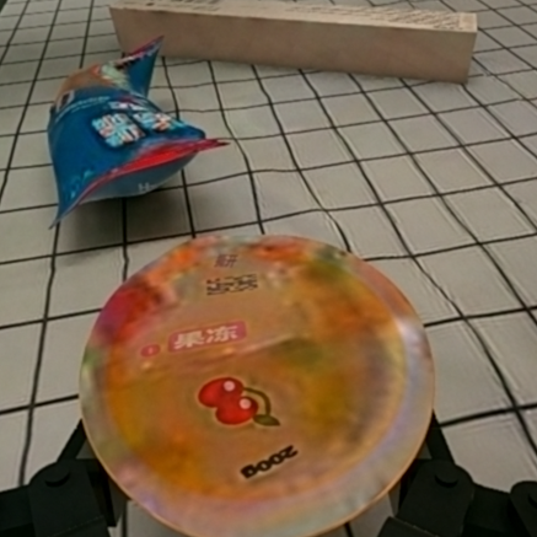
> L/R offset to the blue snack bag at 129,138 from the tips (cm)? A rough figure will do. Format: JSON Use signs: + is left.
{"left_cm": 8}
> State the distance between the gripper fingertips and the long white box at 269,25. In cm, please. A rough figure will do. Format: JSON
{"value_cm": 36}
> what depth is the blue snack bag at
In cm, please. A rough figure will do. Format: JSON
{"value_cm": 27}
> Need the vertical delta between the gripper's pointing axis and the blue snack bag in tool coordinates. In cm, please. A rough figure will do. Format: JSON Positive means down.
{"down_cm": -6}
